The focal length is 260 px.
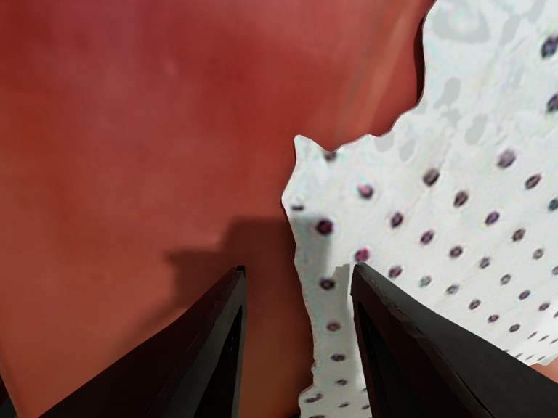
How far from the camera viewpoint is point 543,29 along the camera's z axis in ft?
0.268

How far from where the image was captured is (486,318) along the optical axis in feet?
0.475

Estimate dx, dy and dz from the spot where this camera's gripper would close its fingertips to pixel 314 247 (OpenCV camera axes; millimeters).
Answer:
(7, -10, 9)

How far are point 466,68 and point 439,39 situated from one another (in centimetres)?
1.4

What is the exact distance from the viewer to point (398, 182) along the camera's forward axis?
100 millimetres

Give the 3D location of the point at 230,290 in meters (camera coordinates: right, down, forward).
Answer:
(-0.014, 0.024, 0.076)

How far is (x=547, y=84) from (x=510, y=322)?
13.2 cm

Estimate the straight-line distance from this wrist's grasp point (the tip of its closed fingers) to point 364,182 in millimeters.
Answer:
44

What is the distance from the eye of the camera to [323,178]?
0.095 meters

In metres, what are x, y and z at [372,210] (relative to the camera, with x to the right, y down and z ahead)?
(0.037, 0.000, 0.101)

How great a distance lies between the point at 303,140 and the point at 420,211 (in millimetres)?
59

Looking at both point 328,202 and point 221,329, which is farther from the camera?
point 328,202

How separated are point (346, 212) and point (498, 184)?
67mm

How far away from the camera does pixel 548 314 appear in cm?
15.4

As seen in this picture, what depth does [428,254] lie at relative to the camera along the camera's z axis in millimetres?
117

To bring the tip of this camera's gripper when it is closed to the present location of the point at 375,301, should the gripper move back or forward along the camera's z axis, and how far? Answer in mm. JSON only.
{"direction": "back", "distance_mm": 28}

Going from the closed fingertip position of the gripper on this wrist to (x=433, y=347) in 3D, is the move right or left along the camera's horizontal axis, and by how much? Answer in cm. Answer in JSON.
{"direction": "right", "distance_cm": 2.1}

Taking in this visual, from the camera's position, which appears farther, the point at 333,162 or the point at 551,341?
the point at 551,341

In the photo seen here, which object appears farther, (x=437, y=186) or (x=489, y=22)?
(x=437, y=186)

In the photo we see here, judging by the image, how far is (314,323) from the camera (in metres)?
0.125

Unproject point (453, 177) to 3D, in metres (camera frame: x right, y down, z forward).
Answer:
(0.071, -0.013, 0.104)

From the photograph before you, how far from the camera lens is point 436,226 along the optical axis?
0.112 meters

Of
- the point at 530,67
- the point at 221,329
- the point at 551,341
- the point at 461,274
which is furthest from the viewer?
the point at 551,341

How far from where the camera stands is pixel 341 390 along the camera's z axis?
15.3cm

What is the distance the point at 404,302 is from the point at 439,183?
0.063 metres

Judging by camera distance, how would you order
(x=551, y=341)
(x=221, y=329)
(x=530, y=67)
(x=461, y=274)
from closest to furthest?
(x=221, y=329) → (x=530, y=67) → (x=461, y=274) → (x=551, y=341)

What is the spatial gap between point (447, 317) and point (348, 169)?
0.108m
